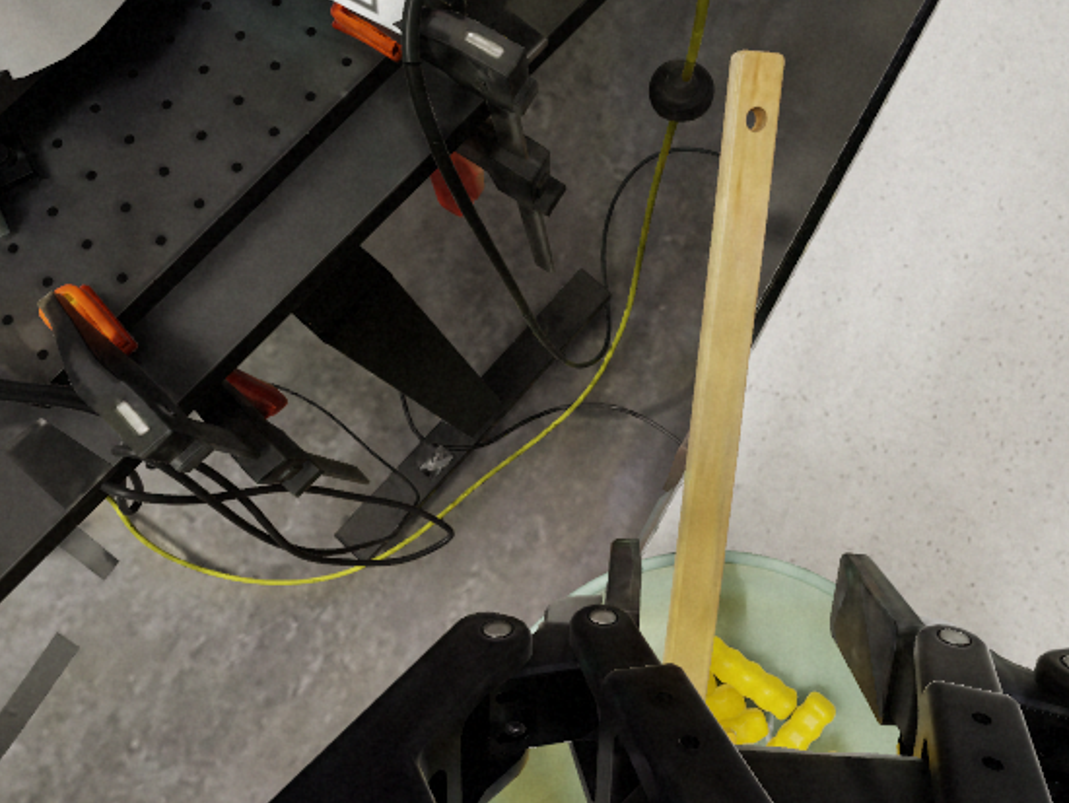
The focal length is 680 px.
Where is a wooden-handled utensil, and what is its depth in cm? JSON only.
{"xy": [751, 154], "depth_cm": 16.9}
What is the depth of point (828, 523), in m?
0.32
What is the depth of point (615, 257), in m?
1.24
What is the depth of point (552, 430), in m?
1.20
